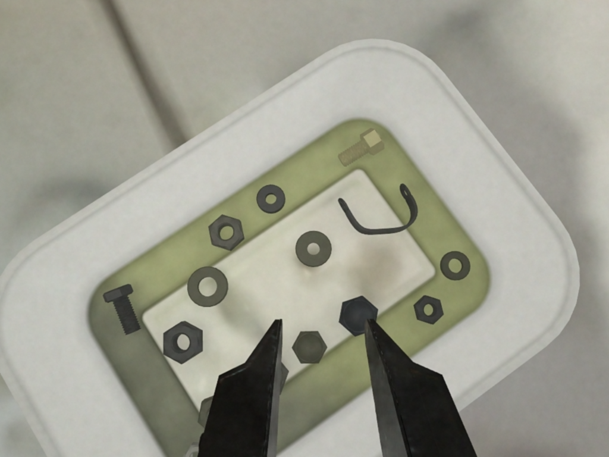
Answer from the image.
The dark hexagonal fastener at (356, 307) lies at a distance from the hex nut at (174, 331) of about 3.0 in.
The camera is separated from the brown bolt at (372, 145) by 7.9 in.
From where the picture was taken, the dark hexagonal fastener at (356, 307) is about 7.4 in away.
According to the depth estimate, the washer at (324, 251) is 7.9 in from the camera.
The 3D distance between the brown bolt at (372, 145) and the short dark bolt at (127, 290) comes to 4.8 in.
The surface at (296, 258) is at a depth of 7.9 in.
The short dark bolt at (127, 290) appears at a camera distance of 7.6 in.
